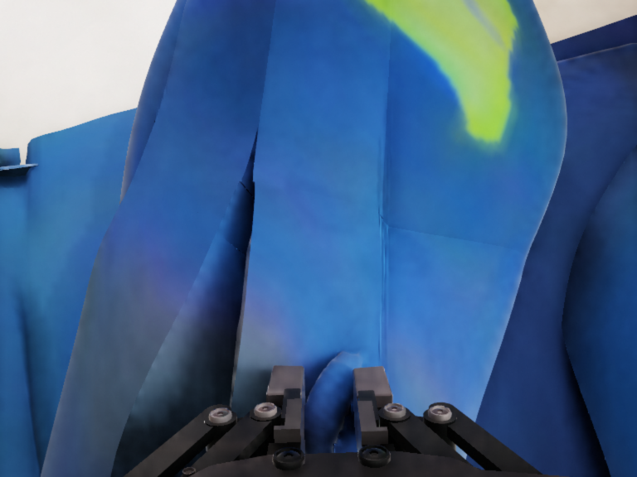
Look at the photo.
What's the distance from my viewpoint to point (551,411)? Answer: Roughly 273 mm.
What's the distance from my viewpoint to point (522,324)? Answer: Roughly 285 mm.
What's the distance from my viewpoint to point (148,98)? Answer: Roughly 259 mm.
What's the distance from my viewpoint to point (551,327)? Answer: Roughly 286 mm.
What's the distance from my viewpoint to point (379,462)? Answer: Roughly 109 mm.
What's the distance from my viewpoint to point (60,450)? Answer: Roughly 172 mm.
